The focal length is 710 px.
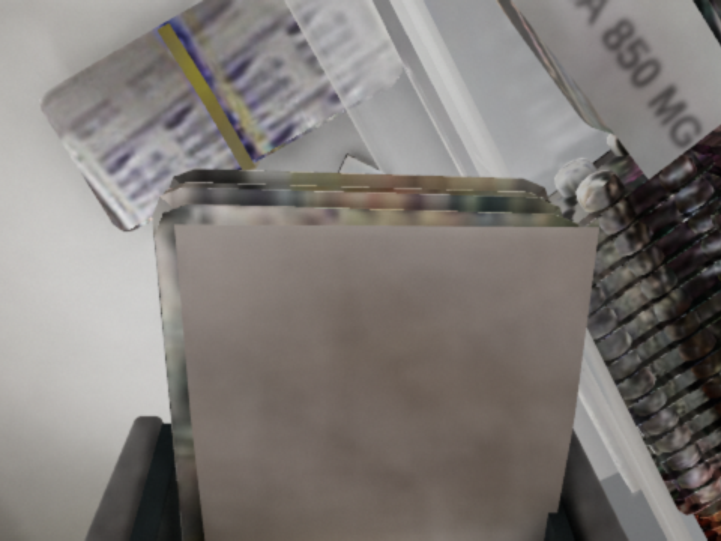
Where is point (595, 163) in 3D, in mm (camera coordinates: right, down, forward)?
(72, -33, 220)

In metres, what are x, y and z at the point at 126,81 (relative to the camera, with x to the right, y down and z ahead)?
(-0.062, -0.050, 0.185)

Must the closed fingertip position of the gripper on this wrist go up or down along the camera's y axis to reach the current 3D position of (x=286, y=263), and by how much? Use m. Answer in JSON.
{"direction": "up", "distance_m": 0.030}

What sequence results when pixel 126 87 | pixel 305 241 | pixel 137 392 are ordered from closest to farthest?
pixel 305 241 < pixel 126 87 < pixel 137 392

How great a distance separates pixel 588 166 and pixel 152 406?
0.568ft

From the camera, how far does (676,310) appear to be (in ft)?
0.67

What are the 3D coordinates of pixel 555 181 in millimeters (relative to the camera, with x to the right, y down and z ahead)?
(58, -27, 216)

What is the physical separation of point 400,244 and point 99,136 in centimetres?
14.1

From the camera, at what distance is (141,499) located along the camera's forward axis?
0.08m

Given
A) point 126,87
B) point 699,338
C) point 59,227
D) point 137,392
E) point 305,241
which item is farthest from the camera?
point 137,392

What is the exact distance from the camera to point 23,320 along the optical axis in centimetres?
24.8

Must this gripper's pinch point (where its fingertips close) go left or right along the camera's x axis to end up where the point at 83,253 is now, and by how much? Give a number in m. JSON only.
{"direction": "left", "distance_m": 0.094}

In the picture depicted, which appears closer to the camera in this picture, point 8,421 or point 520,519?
point 520,519

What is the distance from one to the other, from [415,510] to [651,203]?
14.0cm

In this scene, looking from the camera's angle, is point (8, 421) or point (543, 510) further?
point (8, 421)

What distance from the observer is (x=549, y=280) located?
76 mm

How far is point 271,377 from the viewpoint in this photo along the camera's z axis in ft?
0.26

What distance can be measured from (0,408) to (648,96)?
0.789 feet

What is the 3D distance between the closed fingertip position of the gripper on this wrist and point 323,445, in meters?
0.02

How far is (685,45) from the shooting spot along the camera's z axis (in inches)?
5.11

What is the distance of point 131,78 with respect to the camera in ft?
0.60

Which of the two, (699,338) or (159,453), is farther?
(699,338)

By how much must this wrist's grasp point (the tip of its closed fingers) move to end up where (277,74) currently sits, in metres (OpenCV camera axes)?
(-0.020, -0.081, 0.084)

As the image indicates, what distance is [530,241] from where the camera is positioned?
0.07m

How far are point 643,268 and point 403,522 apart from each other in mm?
139

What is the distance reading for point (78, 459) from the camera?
26.8 centimetres

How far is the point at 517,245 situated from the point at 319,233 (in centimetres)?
2.1
